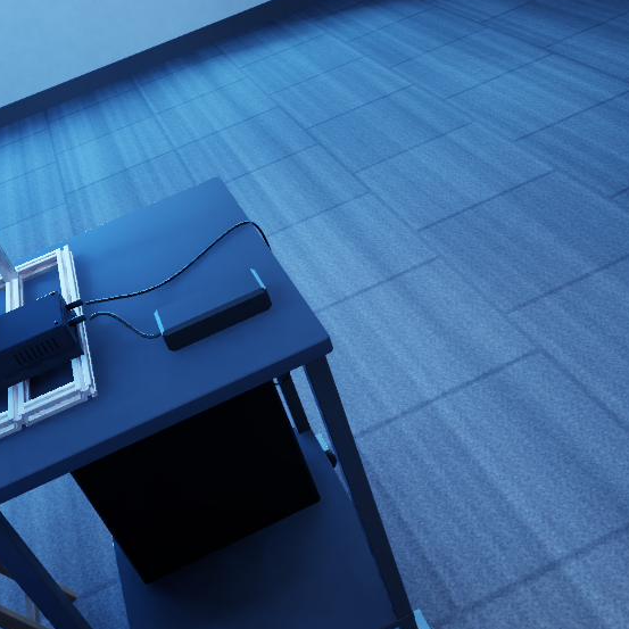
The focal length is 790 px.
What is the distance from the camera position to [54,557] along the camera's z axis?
1.77 m

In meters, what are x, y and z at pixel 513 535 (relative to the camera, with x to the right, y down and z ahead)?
(0.378, 0.419, 1.516)

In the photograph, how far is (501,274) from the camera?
214.4cm

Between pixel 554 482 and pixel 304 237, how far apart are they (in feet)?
4.09

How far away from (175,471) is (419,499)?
550 mm

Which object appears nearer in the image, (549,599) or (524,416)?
(549,599)

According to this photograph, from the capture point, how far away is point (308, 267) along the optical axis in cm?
241.5

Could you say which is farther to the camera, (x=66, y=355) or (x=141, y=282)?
(x=141, y=282)

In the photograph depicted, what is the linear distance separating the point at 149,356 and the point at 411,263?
1.41 meters

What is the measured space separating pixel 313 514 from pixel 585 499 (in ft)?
1.72

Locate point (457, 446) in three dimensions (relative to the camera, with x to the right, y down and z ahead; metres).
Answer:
(0.309, 0.285, 1.720)

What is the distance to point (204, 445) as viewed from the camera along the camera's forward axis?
4.380 ft

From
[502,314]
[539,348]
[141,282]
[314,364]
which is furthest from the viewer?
[502,314]

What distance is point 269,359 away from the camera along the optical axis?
3.026 feet

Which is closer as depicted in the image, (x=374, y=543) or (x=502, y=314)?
(x=374, y=543)

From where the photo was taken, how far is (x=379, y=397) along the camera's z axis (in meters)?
1.90

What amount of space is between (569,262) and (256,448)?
1.13 m

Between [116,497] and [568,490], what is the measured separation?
2.824 feet

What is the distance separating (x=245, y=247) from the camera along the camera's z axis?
3.727 ft

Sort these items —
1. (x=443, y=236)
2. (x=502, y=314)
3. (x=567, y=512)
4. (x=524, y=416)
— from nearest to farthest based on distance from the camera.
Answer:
(x=567, y=512) → (x=524, y=416) → (x=502, y=314) → (x=443, y=236)

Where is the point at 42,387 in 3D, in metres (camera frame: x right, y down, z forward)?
(-0.344, 0.092, 0.998)

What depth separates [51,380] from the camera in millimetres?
1005

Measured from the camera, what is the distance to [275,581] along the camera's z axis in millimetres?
1395
